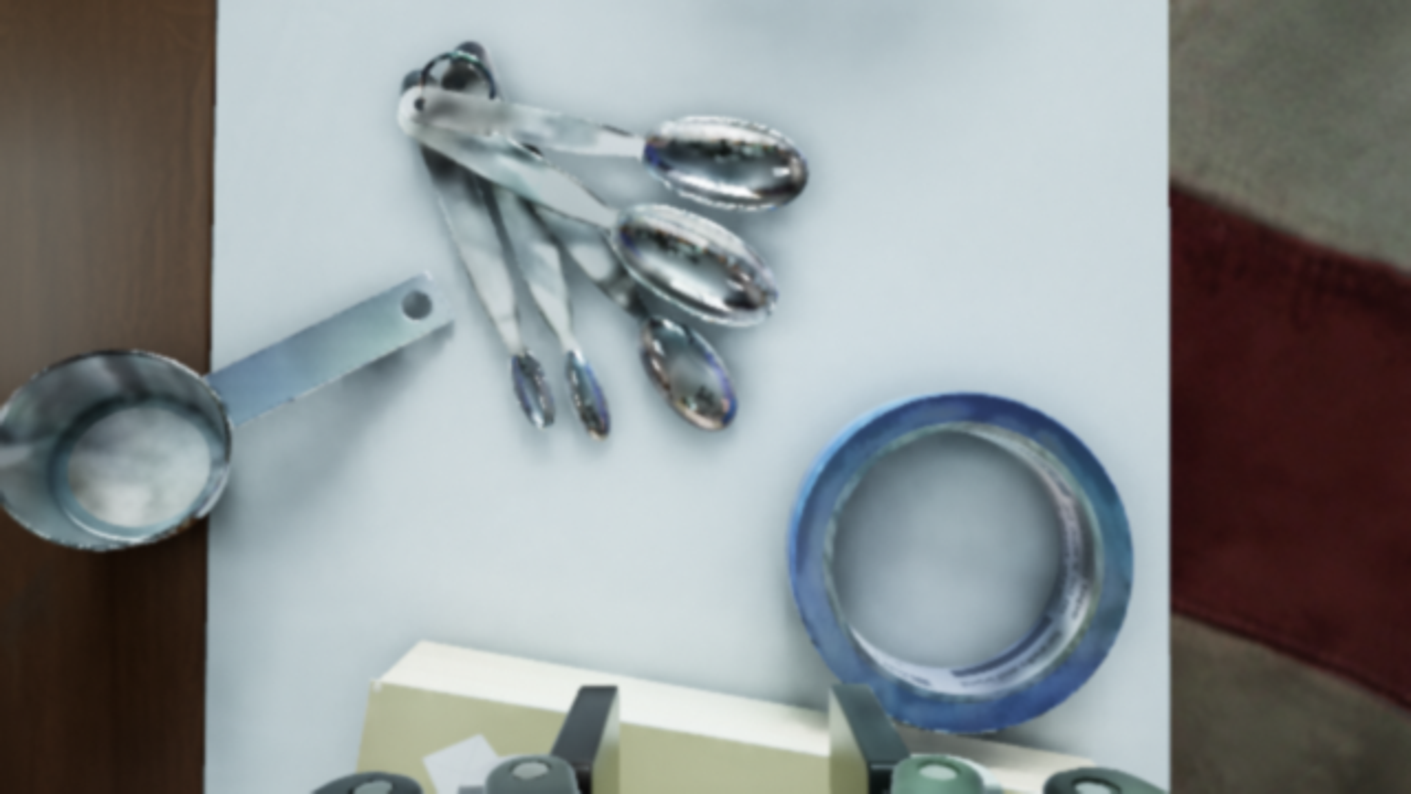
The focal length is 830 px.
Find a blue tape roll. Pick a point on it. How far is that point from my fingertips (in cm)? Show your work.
Where the fingertips would meet: pixel (725, 738), depth ~ 15.5 cm
Blue tape roll: pixel (1072, 645), depth ~ 22.8 cm
Forward = object depth - fingertip depth = 22.8 - 15.5 = 7.3 cm
Right of the fingertips ~ 9.7 cm
Down from the fingertips ~ 0.4 cm
Distance = sqrt(forward**2 + right**2 + down**2) = sqrt(7.3**2 + 9.7**2 + 0.4**2) = 12.1 cm
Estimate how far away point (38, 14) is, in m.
0.26
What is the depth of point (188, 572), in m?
0.26
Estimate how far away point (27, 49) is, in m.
0.26
